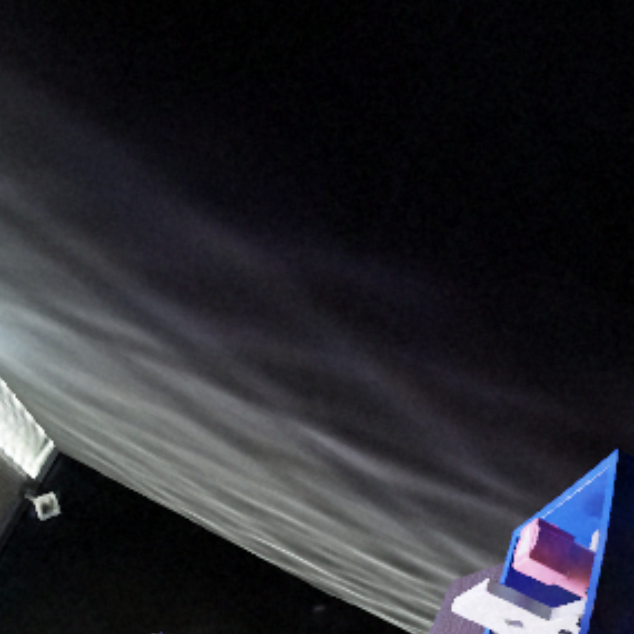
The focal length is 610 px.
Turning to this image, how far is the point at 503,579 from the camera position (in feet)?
1.214

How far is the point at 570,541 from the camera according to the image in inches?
12.72

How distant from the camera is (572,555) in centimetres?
31.5

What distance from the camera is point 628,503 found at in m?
0.286
